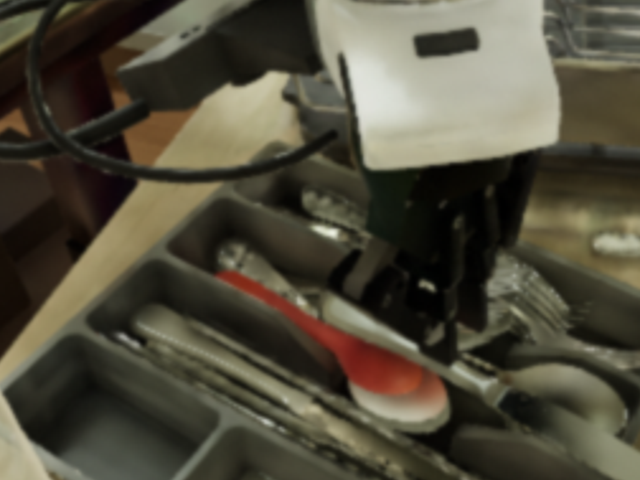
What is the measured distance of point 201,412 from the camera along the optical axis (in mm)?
502

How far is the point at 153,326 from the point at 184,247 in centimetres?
5.6

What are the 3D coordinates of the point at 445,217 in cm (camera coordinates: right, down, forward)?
(5.4, -1.0, 38.7)

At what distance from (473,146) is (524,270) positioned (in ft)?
0.864

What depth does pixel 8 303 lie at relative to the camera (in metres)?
1.598

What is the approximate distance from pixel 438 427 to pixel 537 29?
268mm

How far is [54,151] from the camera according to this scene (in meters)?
0.347

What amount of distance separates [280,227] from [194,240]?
5.6 centimetres

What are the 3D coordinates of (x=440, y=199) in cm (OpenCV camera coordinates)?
(4.8, -1.6, 36.0)

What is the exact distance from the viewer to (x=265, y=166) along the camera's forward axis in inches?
12.65

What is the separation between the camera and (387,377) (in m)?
0.521

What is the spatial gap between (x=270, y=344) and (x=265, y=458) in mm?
81

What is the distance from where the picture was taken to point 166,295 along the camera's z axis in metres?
0.589

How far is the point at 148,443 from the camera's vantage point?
533 mm

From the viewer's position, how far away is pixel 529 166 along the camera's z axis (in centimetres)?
43.3

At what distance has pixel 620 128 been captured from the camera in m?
0.576

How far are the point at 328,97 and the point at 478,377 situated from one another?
30.0cm

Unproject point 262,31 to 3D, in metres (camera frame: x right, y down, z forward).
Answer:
(-0.022, -0.082, 0.363)
